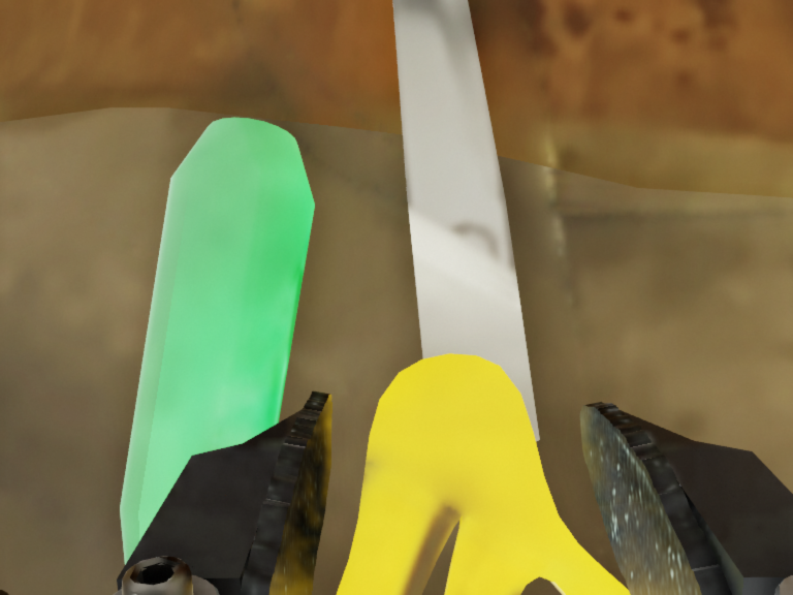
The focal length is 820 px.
(1) You're looking through the wrist camera. How would you move to aim straight at the point at (50, 323)?
a. 7.3 cm to the right, 1.1 cm up
b. 7.3 cm to the left, 1.1 cm up
Solution: b
(2) You're looking through the wrist camera. How would you move to aim straight at the point at (137, 126)?
a. 6.0 cm to the left, 4.5 cm up
b. 6.0 cm to the right, 4.5 cm up
c. 6.0 cm to the left, 4.5 cm down
d. 6.0 cm to the right, 4.5 cm down
Solution: a
(3) You're looking through the wrist camera. How would you move to aim straight at the point at (27, 329)?
a. 7.7 cm to the left, 1.0 cm up
b. 7.7 cm to the right, 1.0 cm up
Solution: a
(4) How far does the TCP still need to travel forward to reach the level of the point at (27, 329)?
a. 3.5 cm
b. 7.1 cm
c. 1.7 cm
Solution: c
